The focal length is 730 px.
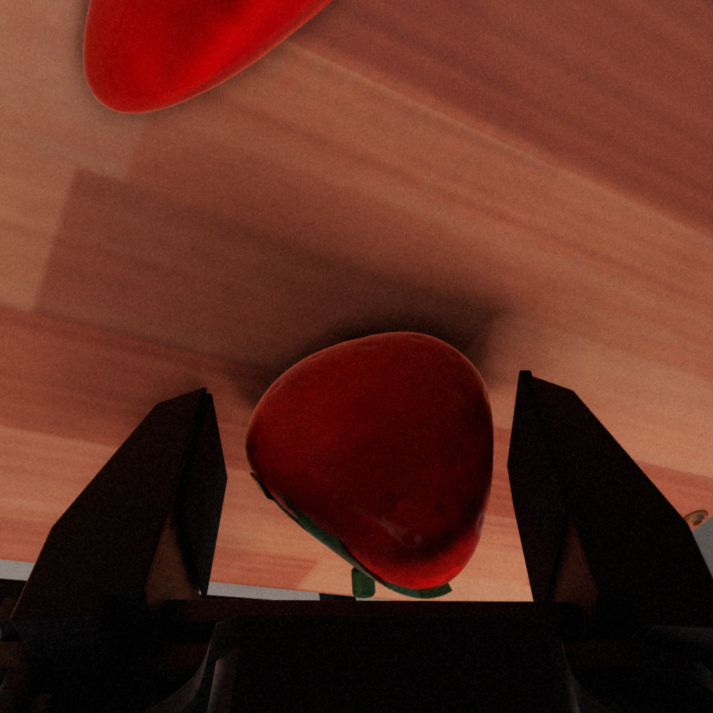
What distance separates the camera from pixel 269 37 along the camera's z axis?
78mm

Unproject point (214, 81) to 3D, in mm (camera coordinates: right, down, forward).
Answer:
(-16, -32, 84)

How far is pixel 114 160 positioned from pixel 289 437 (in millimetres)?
48

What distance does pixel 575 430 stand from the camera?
11.4cm

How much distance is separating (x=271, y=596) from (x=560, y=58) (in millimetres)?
1252

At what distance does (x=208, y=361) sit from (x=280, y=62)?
0.057 meters

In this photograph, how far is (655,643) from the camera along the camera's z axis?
0.276ft

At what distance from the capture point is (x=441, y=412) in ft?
0.378

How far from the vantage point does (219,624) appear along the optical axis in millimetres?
61

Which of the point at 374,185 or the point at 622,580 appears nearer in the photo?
the point at 622,580

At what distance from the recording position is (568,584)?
0.324 feet

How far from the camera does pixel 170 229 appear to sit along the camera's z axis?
11.4cm

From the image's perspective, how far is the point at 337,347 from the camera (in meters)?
0.123

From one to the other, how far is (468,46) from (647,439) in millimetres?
112

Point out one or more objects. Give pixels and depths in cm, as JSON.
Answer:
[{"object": "red strawberry", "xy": [383, 461], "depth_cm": 10.8}]

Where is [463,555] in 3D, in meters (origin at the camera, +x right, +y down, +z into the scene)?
(0.017, 0.032, 0.116)

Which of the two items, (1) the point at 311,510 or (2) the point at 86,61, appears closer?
(2) the point at 86,61
